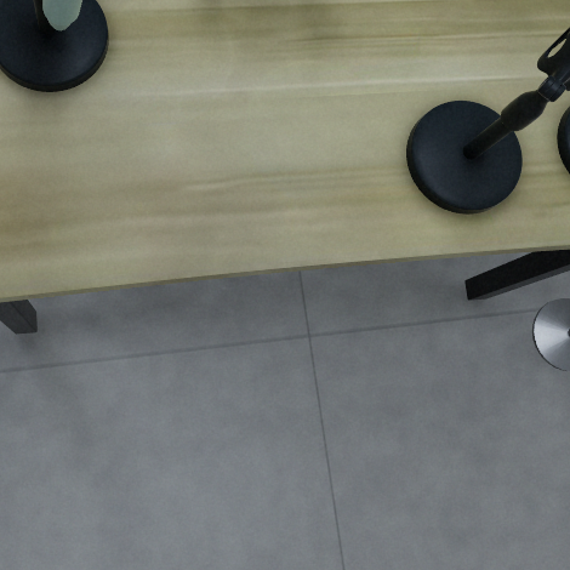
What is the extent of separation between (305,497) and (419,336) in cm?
36.7

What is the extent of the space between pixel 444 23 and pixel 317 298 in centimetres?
76.2

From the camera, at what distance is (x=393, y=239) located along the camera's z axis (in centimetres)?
79.1

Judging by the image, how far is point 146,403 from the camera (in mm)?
1441

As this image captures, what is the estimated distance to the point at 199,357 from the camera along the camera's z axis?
4.835ft

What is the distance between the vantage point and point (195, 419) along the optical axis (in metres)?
1.454

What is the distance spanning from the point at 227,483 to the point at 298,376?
0.752 feet

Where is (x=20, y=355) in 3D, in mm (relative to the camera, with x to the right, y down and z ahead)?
(-472, 126, 1410)

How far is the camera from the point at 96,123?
2.467ft

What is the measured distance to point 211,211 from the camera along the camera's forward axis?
2.493 feet

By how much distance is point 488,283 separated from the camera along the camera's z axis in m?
1.504

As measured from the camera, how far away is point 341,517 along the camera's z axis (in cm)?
147.8

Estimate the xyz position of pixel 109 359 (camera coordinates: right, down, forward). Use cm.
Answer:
(-31.6, 13.3, 144.0)

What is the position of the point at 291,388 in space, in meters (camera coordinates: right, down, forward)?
(0.009, 0.188, 1.498)

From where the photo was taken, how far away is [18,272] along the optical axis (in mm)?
715
